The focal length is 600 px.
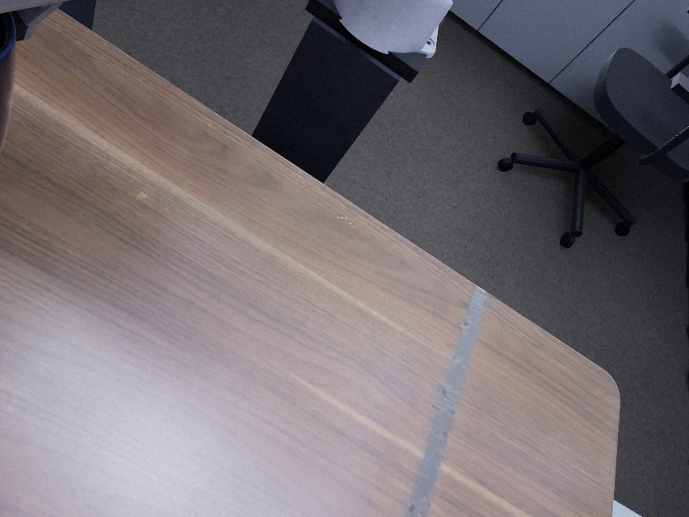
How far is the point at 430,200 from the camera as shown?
6.651 feet

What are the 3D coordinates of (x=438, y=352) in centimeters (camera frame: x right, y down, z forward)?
(9.7, 9.7, 61.8)

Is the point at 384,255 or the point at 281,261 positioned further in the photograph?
the point at 384,255

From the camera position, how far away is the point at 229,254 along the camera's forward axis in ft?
1.843

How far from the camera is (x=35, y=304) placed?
0.464 metres

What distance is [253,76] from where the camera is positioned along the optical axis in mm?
1927

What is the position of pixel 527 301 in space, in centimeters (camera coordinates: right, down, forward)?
(61.5, 14.5, 200.9)

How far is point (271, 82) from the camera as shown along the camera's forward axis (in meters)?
1.951

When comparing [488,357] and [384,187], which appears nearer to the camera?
[488,357]

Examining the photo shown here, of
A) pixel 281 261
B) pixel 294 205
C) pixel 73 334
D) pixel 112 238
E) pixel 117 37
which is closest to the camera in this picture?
pixel 73 334

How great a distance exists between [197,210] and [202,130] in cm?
9.8

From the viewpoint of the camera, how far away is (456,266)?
6.352 ft

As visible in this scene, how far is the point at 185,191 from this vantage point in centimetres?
57.3

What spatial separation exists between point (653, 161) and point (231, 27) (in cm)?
142.8

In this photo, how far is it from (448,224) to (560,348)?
133.1cm

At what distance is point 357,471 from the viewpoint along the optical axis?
1.699 feet

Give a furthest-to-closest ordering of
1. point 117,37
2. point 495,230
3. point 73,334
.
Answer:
point 495,230 > point 117,37 > point 73,334

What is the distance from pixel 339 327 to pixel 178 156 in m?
0.230

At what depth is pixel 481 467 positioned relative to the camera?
0.577 m

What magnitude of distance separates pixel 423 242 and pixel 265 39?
87.8 cm

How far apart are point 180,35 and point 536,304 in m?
1.450

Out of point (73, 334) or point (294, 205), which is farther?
point (294, 205)

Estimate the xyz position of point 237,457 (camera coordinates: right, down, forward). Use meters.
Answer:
(-0.086, 0.159, 0.478)
